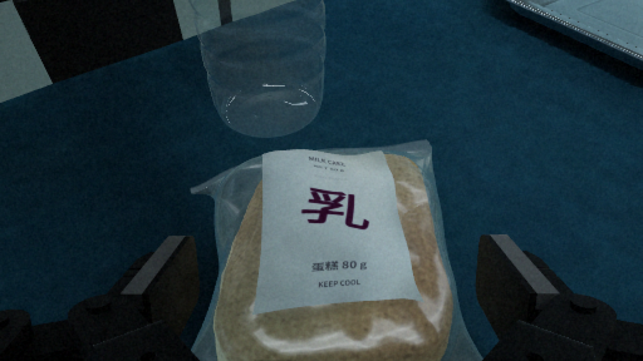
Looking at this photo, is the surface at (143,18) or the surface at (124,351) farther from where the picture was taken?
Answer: surface at (143,18)
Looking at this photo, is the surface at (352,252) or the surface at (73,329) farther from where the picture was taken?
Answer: surface at (352,252)
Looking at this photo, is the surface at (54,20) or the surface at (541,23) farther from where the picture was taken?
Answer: surface at (54,20)
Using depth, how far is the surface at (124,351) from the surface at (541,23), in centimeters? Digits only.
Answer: 36.3
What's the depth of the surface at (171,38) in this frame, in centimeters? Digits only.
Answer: 52.3
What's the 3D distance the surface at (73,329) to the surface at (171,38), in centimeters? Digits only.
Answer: 48.0
